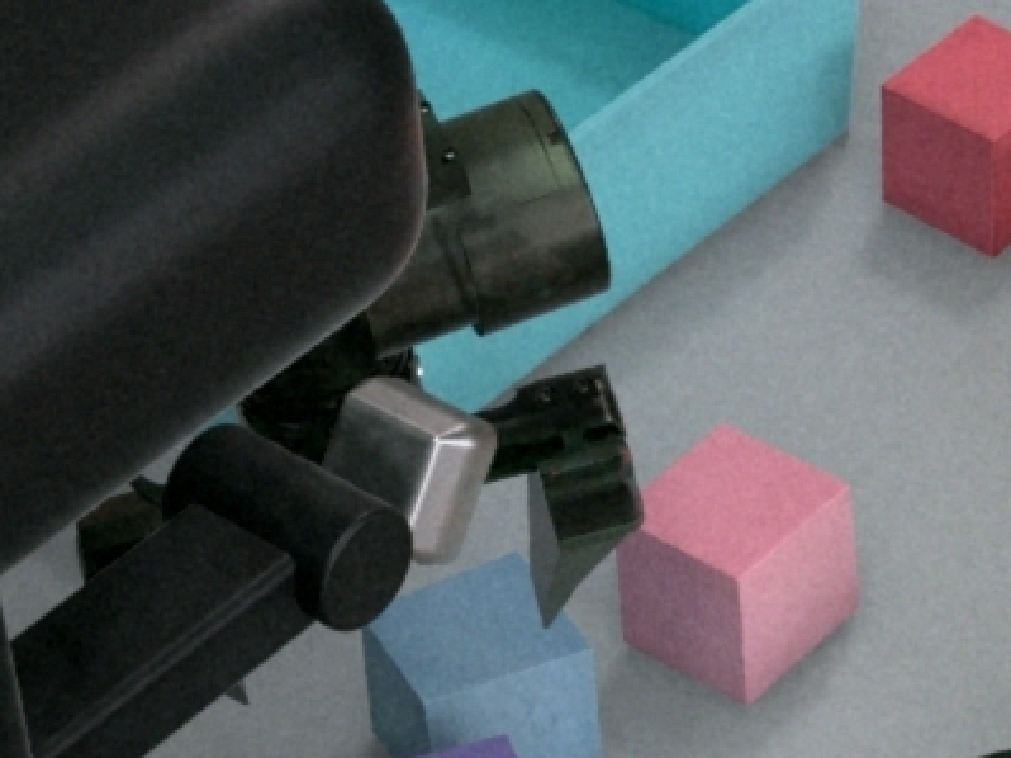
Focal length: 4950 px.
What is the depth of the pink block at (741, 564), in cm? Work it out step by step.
Real size ≈ 8.5 cm
Edge pixels: (687, 673), (794, 459)
Size in the image = √((794 − 687)² + (673 − 459)²) = 239 px
Distance = focal length × real size / size in the image = 4950 × 8.5 / 239 = 176.0 cm
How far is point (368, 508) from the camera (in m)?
1.287
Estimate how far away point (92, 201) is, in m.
1.114
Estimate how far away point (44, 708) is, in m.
1.244
